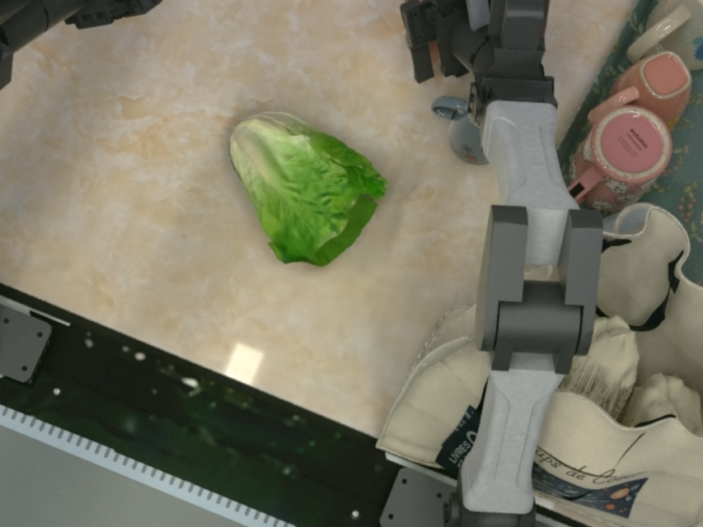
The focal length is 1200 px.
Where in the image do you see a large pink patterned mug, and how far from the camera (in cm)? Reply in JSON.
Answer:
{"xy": [602, 179], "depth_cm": 128.4}

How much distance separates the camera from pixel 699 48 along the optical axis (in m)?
1.36

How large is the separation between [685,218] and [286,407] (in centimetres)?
50.1

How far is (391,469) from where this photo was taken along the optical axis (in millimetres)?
1313

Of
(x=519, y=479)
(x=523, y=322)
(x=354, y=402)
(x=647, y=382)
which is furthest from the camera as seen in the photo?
(x=354, y=402)

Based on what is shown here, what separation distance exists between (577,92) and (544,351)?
1.657 ft

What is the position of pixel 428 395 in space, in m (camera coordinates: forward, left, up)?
(1.219, -0.077, -0.134)

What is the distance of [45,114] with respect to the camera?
54.50 inches

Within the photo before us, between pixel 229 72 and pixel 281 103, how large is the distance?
0.07 metres

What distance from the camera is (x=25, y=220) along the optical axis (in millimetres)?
1358

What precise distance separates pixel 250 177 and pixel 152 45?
8.82 inches

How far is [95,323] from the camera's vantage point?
135.3 cm

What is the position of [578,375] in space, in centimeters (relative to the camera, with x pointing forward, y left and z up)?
(122.4, -23.0, -11.4)

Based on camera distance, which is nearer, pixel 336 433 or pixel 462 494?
pixel 462 494

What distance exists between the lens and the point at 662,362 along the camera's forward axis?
1279mm

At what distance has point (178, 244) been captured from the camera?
1359 mm

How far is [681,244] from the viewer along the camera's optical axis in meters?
1.20

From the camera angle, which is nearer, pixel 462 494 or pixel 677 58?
pixel 462 494

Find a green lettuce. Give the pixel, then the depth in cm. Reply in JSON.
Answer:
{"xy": [318, 190], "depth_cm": 128.7}
